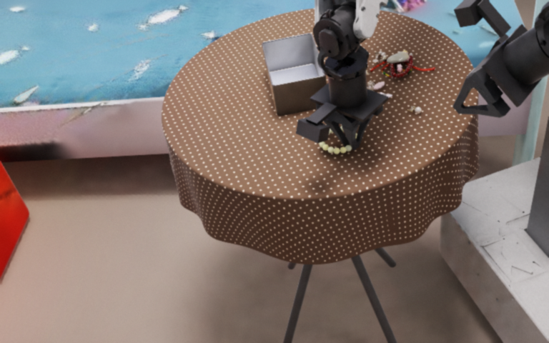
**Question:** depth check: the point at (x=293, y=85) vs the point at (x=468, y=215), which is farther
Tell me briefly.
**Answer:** The point at (x=468, y=215) is further.

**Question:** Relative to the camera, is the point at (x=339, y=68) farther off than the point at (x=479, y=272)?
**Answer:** no

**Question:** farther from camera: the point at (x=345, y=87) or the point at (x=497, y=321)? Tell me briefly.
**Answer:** I think the point at (x=497, y=321).

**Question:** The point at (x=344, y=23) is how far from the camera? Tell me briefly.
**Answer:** It's about 0.871 meters away.

